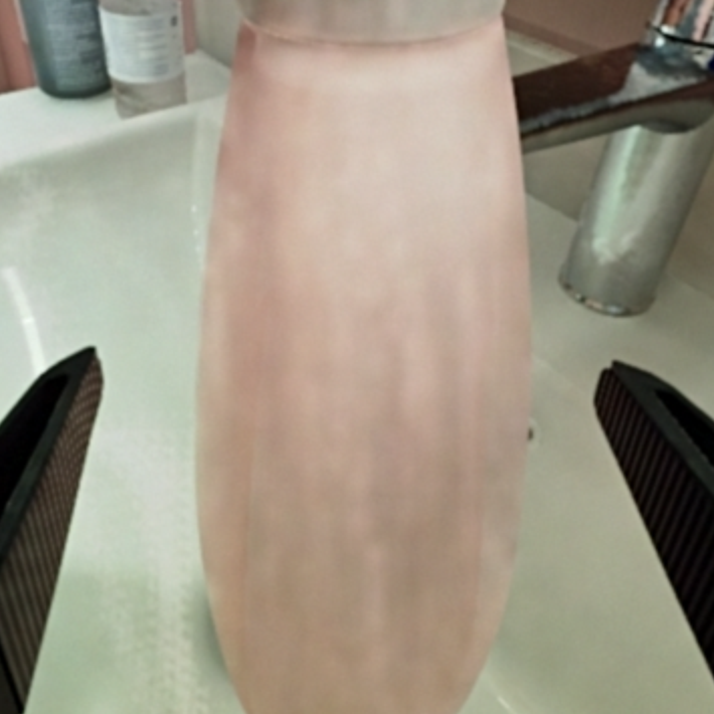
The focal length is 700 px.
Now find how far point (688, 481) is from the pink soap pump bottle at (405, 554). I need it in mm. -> 40 millimeters
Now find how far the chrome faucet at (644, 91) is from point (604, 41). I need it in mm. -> 156 millimeters
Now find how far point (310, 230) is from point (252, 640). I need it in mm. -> 63 millimeters
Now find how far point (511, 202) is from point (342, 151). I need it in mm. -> 22 millimeters
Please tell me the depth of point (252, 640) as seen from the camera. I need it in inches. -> 4.2 inches
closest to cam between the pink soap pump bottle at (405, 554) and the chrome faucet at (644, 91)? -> The pink soap pump bottle
